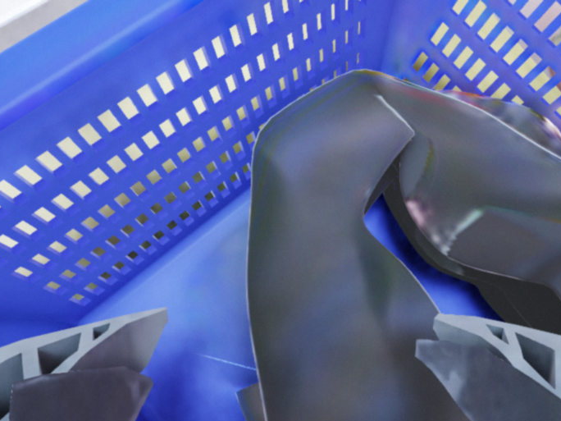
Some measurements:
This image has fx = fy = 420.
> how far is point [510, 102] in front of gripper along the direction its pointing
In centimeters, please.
7.2 cm.
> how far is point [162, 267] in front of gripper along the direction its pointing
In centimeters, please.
8.8 cm.
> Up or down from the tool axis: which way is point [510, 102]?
Up.
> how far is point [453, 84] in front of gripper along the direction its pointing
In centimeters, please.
9.6 cm.
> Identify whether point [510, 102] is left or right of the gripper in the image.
Right.
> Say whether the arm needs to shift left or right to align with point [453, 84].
Right.
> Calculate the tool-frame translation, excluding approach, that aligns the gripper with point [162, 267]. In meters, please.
0.066 m left, 0.011 m down.
